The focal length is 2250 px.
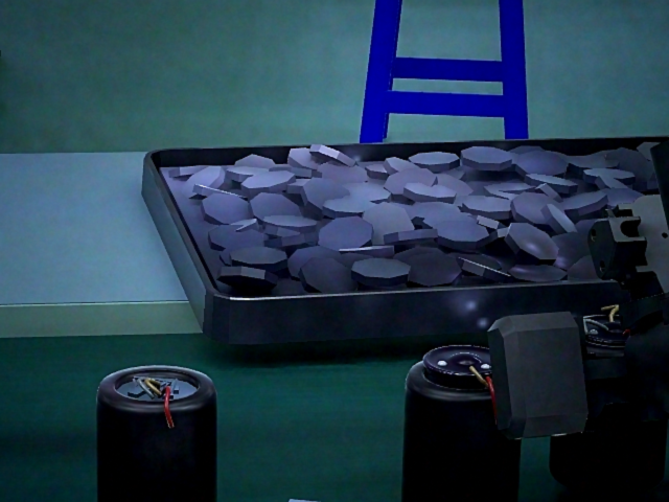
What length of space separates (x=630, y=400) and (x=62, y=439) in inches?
14.18

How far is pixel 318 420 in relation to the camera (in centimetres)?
136.4

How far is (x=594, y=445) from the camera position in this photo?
121.9 cm

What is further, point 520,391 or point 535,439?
point 535,439

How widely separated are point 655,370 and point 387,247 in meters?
0.439

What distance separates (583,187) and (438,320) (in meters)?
0.311

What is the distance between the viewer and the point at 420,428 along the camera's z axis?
1.193 metres

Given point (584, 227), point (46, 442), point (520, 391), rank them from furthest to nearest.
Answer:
point (584, 227)
point (46, 442)
point (520, 391)

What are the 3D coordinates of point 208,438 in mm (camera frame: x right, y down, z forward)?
(-66, 98, 1175)

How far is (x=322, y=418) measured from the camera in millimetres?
1367

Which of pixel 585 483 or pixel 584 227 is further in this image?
pixel 584 227

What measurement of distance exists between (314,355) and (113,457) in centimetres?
32.3

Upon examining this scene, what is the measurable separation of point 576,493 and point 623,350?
0.107 m

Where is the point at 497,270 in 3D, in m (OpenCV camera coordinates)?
(0.110, 0.013, 1.517)

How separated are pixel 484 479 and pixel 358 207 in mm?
439

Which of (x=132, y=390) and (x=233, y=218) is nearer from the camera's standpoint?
(x=132, y=390)

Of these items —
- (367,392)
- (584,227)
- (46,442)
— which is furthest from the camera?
(584,227)

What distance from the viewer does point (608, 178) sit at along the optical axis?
66.18 inches

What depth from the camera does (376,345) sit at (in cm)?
149.2

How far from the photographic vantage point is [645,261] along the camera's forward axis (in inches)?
44.37

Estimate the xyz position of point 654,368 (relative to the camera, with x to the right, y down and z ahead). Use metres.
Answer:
(0.159, 0.058, 1.114)

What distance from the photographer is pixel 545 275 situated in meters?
1.492

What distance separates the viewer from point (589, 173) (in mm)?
1705
